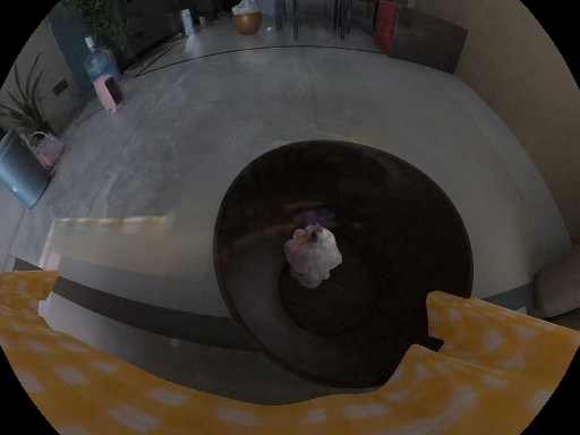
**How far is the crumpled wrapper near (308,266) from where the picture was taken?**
Roughly 30.5 centimeters

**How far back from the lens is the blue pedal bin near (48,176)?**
Roughly 62.9 centimeters

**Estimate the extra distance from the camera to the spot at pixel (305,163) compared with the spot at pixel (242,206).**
Roughly 4.0 centimeters

